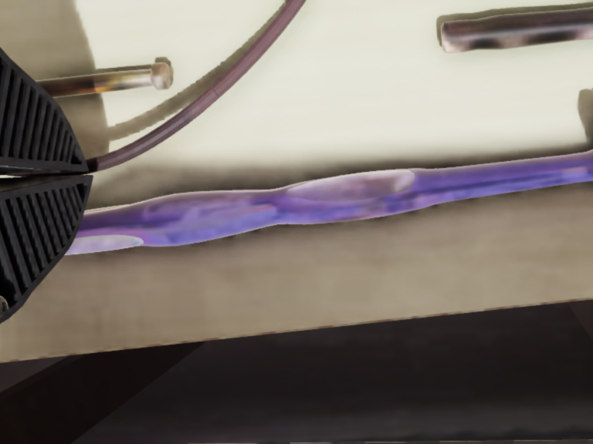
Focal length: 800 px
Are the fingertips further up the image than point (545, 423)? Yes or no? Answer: yes
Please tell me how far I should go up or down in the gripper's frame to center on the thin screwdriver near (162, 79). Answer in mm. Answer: up: 23
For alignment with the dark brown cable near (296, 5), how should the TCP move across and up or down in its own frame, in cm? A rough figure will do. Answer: right: 6 / up: 4
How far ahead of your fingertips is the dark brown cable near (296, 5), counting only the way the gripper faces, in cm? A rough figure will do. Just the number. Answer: 2
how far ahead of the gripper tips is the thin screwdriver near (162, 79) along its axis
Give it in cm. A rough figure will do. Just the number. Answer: 2
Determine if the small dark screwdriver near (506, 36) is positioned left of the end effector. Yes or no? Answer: no
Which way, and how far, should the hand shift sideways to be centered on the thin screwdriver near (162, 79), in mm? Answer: right: 24
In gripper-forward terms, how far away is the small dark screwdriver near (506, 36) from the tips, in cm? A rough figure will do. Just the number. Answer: 2
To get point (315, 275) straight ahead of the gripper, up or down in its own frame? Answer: down
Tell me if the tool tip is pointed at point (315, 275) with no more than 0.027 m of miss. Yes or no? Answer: no
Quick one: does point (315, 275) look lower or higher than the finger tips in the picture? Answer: lower
